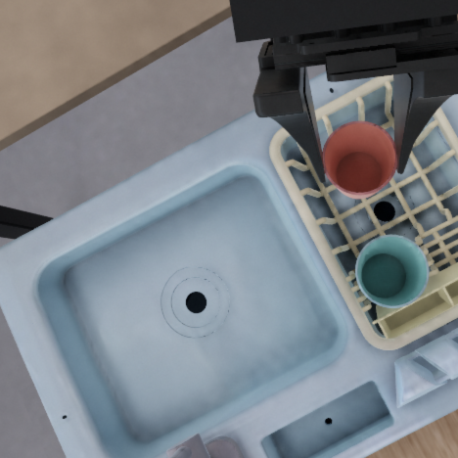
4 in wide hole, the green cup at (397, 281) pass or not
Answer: yep
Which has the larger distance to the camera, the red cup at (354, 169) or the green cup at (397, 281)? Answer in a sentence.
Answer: My answer is the green cup.
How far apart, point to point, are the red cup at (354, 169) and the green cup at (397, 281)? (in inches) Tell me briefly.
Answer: approx 4.9 in
